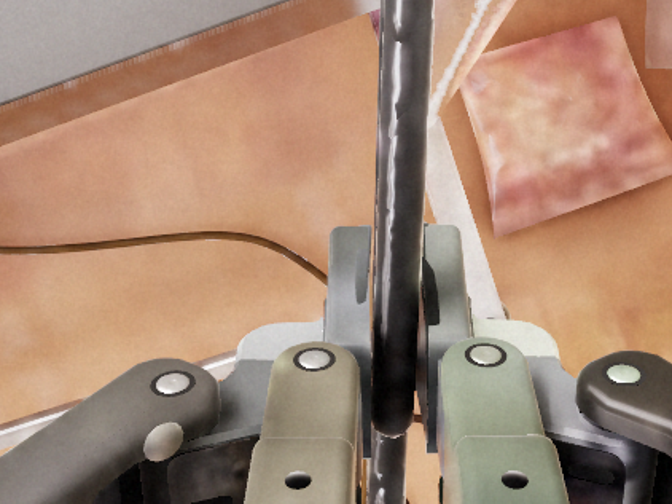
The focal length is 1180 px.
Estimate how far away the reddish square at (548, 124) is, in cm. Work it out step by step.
True span ≈ 13.1 cm
Opposite edges: (479, 149), (644, 90)
Span in the image = √((644 - 479)² + (149 - 90)²) = 175 px
Depth = focal length · true span / span in the image = 1180 · 13.1 / 175 = 88.3 cm
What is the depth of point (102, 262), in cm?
92.3
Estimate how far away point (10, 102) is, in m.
0.469
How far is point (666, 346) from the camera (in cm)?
92.1
